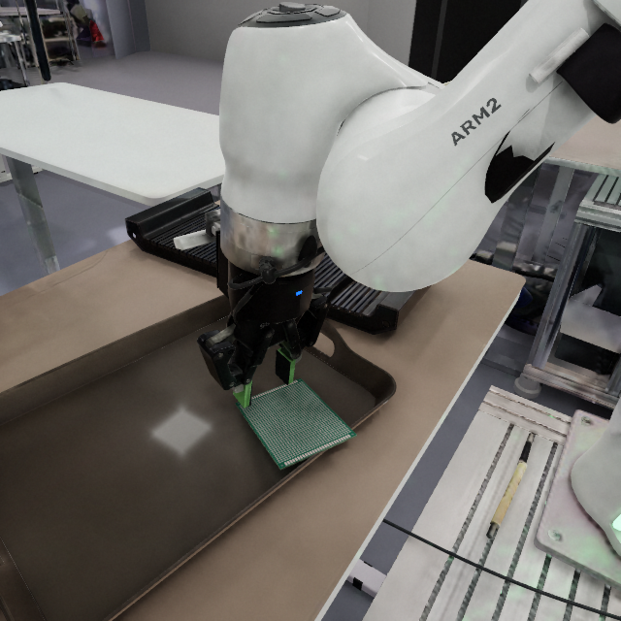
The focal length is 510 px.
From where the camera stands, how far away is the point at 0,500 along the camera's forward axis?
0.444 metres

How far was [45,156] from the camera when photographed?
1.219 meters

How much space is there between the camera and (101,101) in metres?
1.724

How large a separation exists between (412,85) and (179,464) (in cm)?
37.9

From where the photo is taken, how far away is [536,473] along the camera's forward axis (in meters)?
0.664

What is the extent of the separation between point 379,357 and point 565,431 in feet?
1.027

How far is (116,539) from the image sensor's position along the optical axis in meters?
0.417

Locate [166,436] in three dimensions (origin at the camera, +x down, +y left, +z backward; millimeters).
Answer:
(126, 144, -511)

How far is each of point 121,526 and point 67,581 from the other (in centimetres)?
5.4

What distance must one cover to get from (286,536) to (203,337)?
0.600ft

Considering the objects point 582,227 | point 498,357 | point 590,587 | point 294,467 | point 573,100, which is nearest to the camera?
point 573,100

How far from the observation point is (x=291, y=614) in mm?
376

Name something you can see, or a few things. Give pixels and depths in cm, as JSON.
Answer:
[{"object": "pen", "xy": [497, 516], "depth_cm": 59.6}, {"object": "green circuit board", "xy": [307, 420], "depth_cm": 50.9}]

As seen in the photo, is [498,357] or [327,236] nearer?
[327,236]

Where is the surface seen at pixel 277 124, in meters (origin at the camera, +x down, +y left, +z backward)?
(-0.117, 0.020, -0.321)

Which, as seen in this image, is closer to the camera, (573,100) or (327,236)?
(573,100)

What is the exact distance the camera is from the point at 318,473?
1.582 feet

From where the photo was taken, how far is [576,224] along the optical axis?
149.2 centimetres
